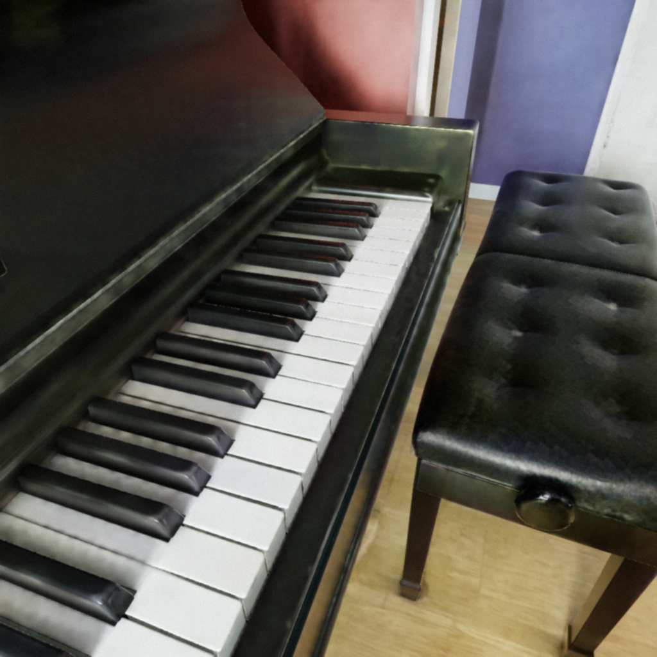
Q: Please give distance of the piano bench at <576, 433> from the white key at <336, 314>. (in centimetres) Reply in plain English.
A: In the real scene, the piano bench at <576, 433> and the white key at <336, 314> are separated by 40.4 cm, point to point.
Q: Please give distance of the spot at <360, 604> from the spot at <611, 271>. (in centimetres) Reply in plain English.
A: In the real scene, the spot at <360, 604> and the spot at <611, 271> are separated by 76.6 cm, point to point.
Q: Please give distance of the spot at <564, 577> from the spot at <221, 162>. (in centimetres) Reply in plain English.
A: In the real scene, the spot at <564, 577> and the spot at <221, 162> are separated by 99.4 cm, point to point.
